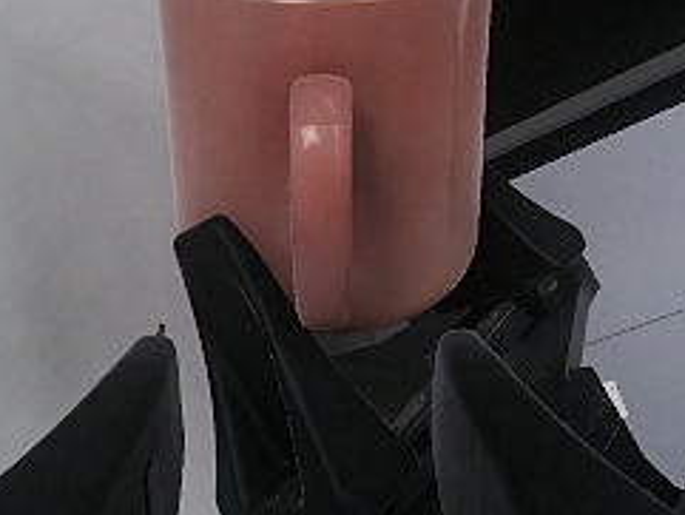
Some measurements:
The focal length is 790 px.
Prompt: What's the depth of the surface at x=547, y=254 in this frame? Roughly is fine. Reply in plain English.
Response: Approximately 0.24 m.

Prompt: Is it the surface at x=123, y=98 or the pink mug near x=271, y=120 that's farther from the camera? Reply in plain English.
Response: Probably the surface at x=123, y=98.

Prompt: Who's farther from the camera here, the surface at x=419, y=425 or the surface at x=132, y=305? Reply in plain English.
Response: Probably the surface at x=132, y=305.

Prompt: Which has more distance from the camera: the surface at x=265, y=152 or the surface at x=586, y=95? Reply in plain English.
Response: Probably the surface at x=586, y=95.

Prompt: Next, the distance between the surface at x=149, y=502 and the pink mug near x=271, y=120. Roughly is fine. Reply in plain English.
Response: Roughly 0.09 m in a straight line.

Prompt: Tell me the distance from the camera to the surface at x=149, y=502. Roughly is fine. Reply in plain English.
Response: Maybe 0.10 m.

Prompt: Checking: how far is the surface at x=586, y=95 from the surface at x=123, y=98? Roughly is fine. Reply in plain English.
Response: Around 1.37 m, point to point.

